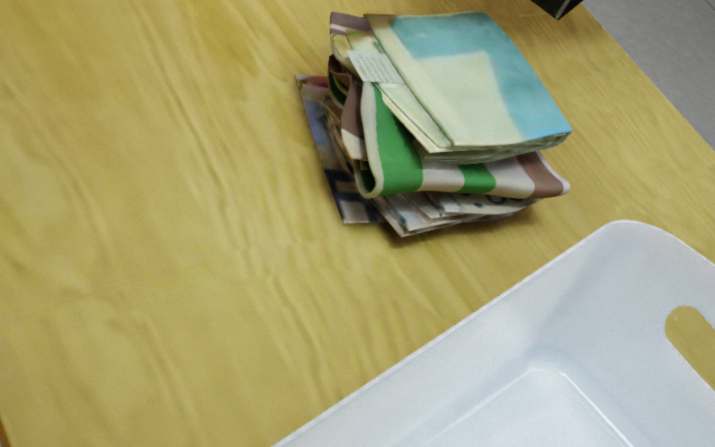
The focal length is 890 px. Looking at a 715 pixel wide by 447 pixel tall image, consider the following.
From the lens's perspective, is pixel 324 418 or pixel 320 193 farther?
pixel 320 193

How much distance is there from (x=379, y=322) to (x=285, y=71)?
0.210 meters

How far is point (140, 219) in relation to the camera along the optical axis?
513 millimetres

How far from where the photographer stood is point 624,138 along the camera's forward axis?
72.3 cm

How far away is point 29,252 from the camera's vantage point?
47.7 cm

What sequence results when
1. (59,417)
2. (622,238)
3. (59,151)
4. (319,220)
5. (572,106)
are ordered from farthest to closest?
(572,106) > (319,220) > (59,151) > (622,238) > (59,417)

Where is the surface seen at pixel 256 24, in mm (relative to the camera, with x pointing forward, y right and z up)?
(655, -74, 147)

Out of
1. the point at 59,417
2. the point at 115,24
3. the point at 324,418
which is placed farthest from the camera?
the point at 115,24

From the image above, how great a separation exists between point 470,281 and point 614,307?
9.6 cm

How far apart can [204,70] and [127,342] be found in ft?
0.720

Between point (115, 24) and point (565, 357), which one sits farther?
point (115, 24)

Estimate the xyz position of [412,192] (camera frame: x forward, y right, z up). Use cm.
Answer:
(56.6, 3.5, 2.0)

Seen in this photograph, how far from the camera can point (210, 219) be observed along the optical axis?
53.0cm

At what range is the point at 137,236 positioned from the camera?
50.6 cm

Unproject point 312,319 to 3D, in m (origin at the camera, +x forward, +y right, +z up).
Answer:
(0.510, -0.026, -0.055)

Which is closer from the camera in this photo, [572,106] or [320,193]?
[320,193]

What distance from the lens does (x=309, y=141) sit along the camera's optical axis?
598mm

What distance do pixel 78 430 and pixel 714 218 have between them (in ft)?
1.657

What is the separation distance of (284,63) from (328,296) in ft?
0.652

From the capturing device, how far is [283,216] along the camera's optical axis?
55.0cm

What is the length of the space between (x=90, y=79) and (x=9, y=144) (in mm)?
75

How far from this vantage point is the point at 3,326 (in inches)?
17.58

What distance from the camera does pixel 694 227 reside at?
681mm
